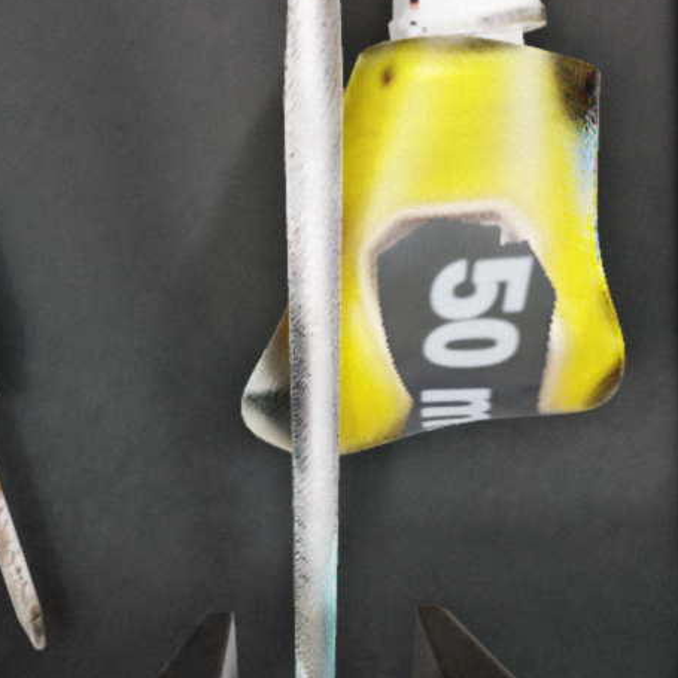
Question: Which of these two is further from the camera: the surface at (105, 301), the surface at (349, 143)?
Answer: The surface at (105, 301).

Question: Could you estimate how far the surface at (626, 507) is from the camera?
Answer: ~13.7 centimetres.

Question: How far is the surface at (137, 663) from me, looking through this camera?
Answer: ~14.3 centimetres.

Question: What's the range from the camera to the surface at (564, 271)?
Answer: ~10.0 centimetres.

Question: How far from the camera would you say the surface at (185, 562) is?
Answer: ~13.7 centimetres.

Question: Give the depth of the surface at (428, 434) relative to the camera.
Answer: ~13.1 centimetres.

